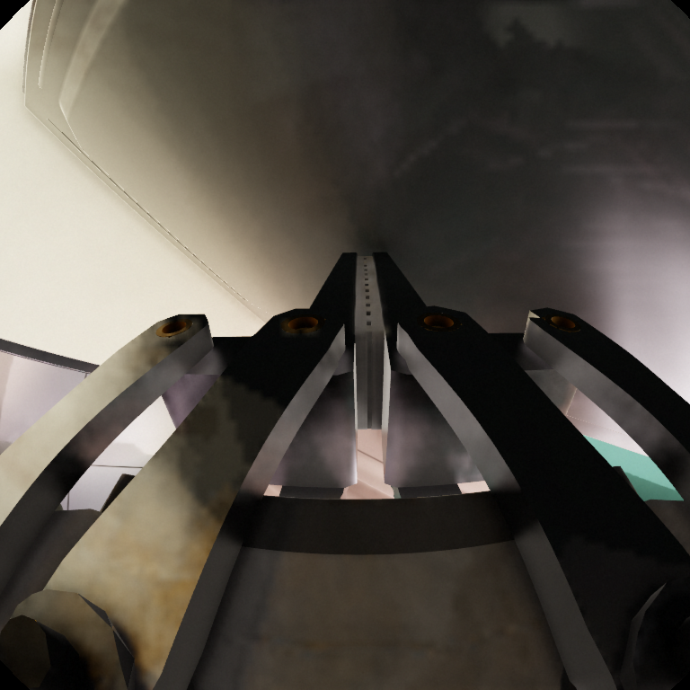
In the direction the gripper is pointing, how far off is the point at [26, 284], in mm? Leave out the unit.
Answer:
38
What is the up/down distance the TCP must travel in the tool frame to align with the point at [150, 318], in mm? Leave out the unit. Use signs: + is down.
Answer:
60
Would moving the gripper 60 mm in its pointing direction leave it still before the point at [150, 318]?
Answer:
Yes.
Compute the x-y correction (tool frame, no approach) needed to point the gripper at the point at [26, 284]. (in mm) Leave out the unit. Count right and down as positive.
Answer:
[-227, -3]
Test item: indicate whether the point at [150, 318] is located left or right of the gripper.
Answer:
left
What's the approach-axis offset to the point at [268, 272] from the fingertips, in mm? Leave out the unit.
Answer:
67
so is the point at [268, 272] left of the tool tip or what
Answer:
Yes.
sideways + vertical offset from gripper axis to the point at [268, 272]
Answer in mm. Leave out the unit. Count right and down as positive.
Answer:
[-51, 14]
